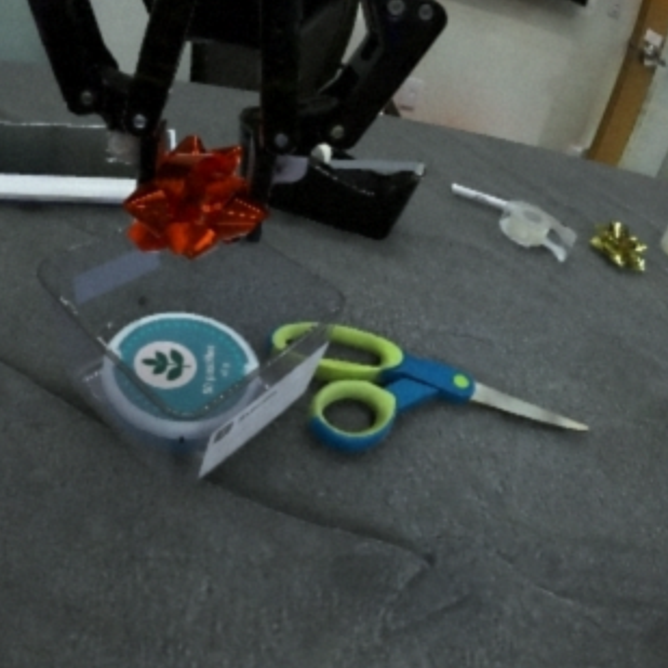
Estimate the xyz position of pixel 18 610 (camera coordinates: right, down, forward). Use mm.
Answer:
(-114, 117, 154)

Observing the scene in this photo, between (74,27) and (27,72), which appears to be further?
(27,72)

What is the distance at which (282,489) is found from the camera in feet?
0.757

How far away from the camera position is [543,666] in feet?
0.623

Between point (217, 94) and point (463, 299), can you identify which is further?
point (217, 94)

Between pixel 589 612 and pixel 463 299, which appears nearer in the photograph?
pixel 589 612

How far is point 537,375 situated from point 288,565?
21.2cm

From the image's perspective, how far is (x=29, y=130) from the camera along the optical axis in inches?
14.75

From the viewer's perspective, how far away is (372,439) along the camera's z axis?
25.5 centimetres

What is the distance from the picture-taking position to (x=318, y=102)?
0.159 m

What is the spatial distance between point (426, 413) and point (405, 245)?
173mm

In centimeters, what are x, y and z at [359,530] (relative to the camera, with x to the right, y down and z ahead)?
(1.2, 8.8, 21.7)

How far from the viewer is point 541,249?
1.542 feet

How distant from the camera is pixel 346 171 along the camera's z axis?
39.1cm

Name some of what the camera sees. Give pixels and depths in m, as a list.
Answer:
- black tape dispenser (377, 208): 0.388 m
- orange-red gift bow (208, 202): 0.158 m

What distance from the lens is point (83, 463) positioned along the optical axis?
0.211 metres

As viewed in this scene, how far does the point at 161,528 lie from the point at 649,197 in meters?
0.809

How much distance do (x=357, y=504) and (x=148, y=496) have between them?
95 mm
